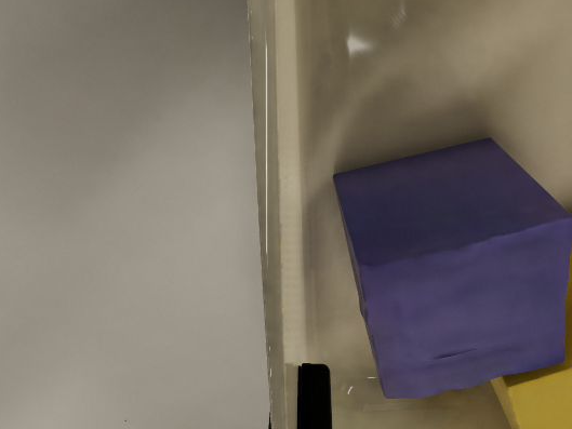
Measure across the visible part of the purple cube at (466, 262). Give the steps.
True size ~ 8.2 cm
Endpoints: (439, 149), (494, 379)
Size in the image = sqrt((494 - 439)**2 + (379 - 149)**2) = 236 px
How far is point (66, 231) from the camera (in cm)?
23.0
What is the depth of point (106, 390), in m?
0.29
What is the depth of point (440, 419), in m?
0.24
